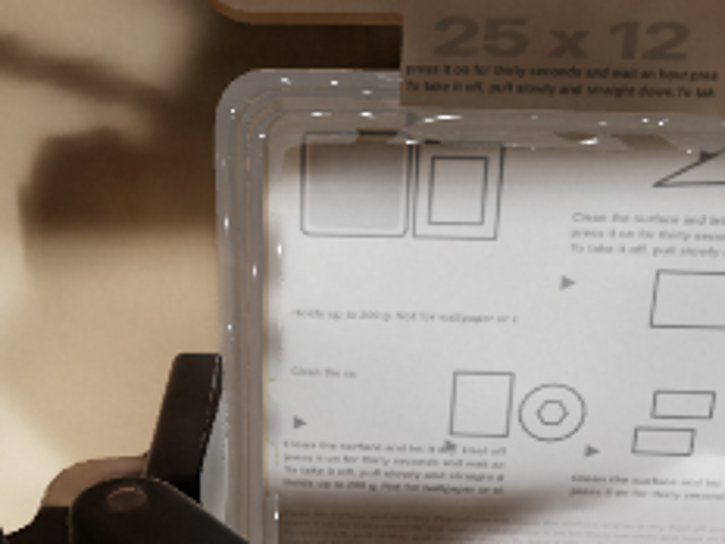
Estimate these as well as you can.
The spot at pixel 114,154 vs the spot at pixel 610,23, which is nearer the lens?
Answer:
the spot at pixel 610,23
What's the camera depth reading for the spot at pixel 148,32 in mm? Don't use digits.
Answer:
one hundred sixty-eight millimetres
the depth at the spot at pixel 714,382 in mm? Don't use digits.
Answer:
one hundred sixty-five millimetres
